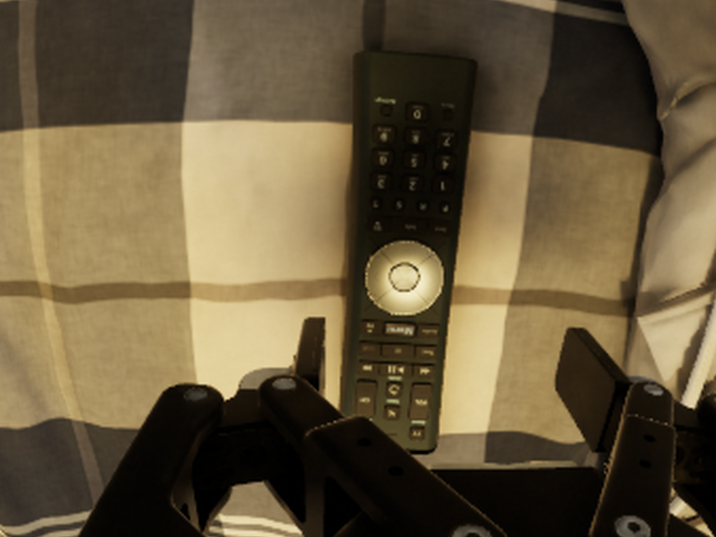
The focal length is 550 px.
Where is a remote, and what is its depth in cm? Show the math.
Location: (408, 204)
Edges: (348, 245), (456, 257)
Size in the image = sqrt((456 - 348)**2 + (257 - 245)**2) = 109 px
Physical size ~ 4.6 cm
Depth = focal length * physical size / size in the image = 550 * 4.6 / 109 = 23.2 cm
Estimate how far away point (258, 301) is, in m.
0.252
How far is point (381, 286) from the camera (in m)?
0.234
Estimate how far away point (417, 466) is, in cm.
8.6
